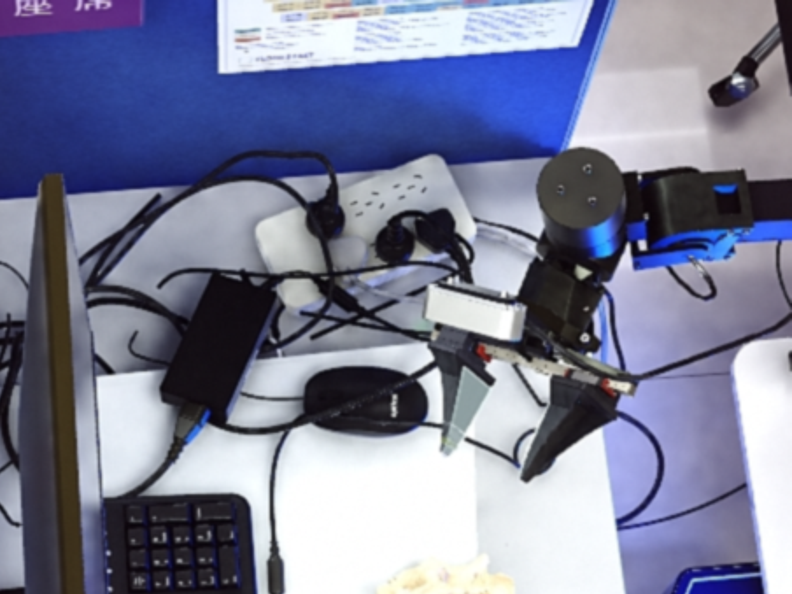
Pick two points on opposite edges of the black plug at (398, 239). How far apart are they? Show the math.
Actual size ≈ 3.8 cm
Opposite edges: (380, 259), (409, 229)
Size in pixels = √((409 − 380)² + (259 − 229)²) = 42 px
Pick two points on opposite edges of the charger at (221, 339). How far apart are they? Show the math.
Actual size ≈ 6.7 cm
Opposite edges: (187, 324), (256, 355)
Size in pixels = √((256 − 187)² + (355 − 324)²) = 76 px
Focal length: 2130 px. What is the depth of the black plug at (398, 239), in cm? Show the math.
Depth = focal length × actual size / size in pixels = 2130 × 3.8 / 42 = 192.7 cm
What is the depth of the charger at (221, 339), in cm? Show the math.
Depth = focal length × actual size / size in pixels = 2130 × 6.7 / 76 = 187.8 cm
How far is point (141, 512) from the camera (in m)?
1.798
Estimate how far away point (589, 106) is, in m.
2.826
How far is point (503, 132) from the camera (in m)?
1.944
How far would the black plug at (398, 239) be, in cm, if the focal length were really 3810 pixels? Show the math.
Depth = focal length × actual size / size in pixels = 3810 × 3.8 / 42 = 344.7 cm
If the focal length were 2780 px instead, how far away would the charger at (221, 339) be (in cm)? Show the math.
Depth = focal length × actual size / size in pixels = 2780 × 6.7 / 76 = 245.1 cm
